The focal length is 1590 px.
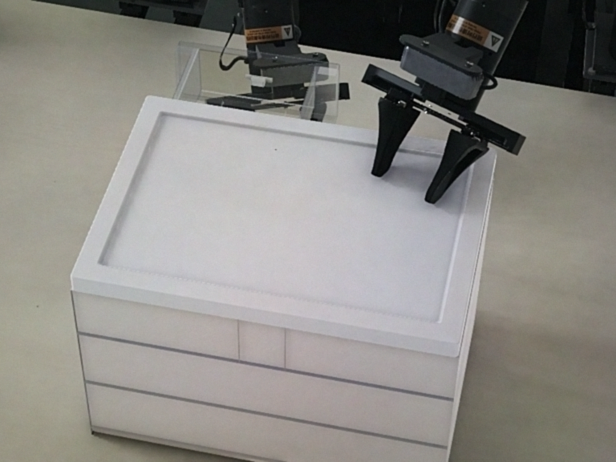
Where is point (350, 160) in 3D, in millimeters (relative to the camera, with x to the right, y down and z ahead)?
(40, -66, 1504)

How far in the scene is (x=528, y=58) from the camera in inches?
98.97

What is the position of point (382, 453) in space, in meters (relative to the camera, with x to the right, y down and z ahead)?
(0.070, 0.209, 1.491)

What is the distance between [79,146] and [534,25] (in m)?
0.900

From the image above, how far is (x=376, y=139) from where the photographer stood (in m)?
1.520

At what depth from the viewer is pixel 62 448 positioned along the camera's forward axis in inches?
61.18

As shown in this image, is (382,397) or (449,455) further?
(449,455)

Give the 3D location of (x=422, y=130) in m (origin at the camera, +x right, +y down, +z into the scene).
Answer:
(0.135, -0.119, 1.874)

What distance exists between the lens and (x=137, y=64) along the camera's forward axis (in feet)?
6.395

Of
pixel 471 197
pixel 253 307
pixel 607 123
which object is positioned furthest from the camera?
pixel 607 123

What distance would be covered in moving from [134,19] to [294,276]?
71.1 cm

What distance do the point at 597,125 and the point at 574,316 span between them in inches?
11.88

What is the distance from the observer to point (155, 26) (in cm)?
199.9

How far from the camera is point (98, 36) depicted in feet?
6.513

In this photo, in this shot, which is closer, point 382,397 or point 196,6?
point 382,397

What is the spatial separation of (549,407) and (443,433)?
18.9 cm

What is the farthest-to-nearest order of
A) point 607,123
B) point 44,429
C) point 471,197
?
1. point 607,123
2. point 44,429
3. point 471,197

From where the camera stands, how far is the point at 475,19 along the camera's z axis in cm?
142.9

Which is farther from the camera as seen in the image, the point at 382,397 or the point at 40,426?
the point at 40,426

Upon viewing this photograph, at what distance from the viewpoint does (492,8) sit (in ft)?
4.676

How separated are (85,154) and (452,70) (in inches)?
23.85

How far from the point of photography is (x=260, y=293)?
4.543 ft

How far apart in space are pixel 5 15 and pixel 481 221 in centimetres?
82.7
